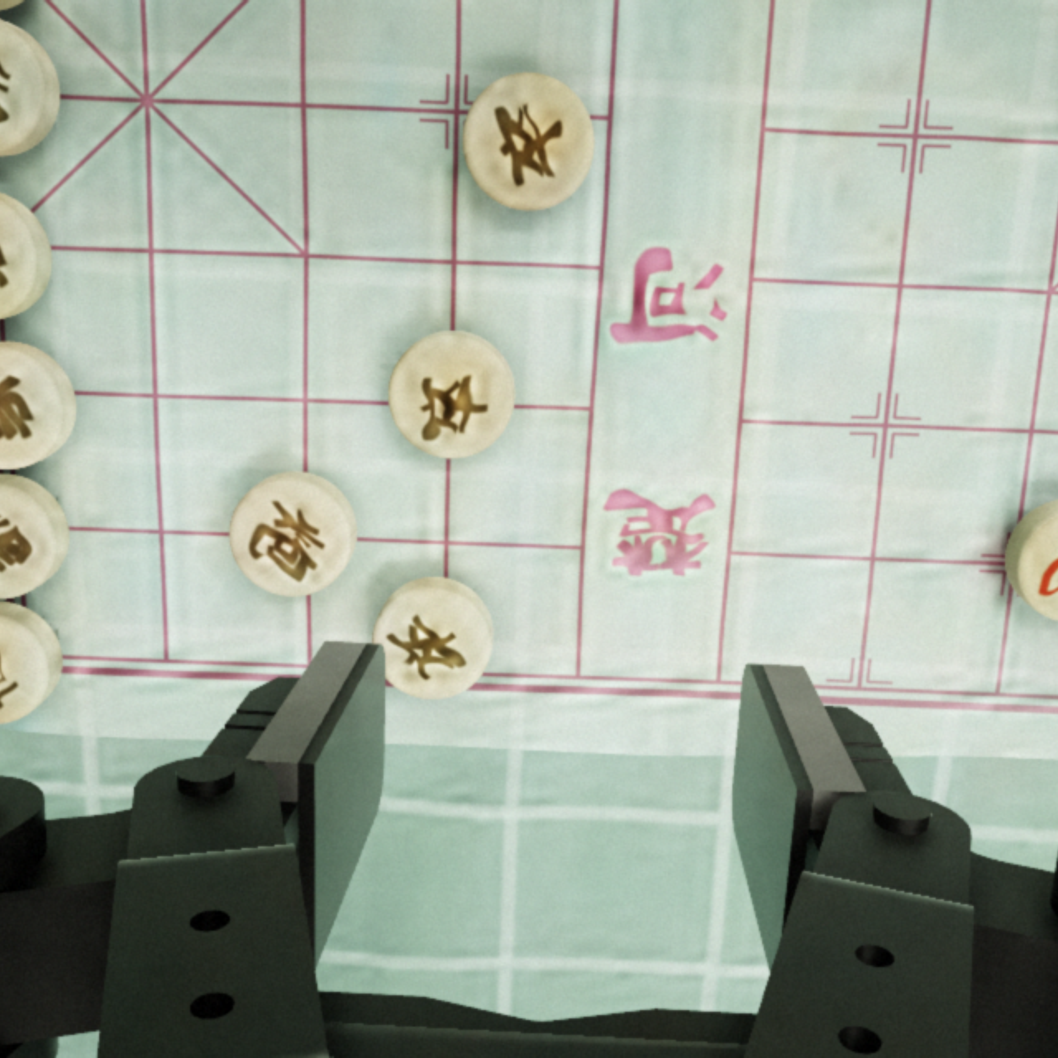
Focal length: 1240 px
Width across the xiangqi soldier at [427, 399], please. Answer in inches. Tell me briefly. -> Around 1.0 inches across.
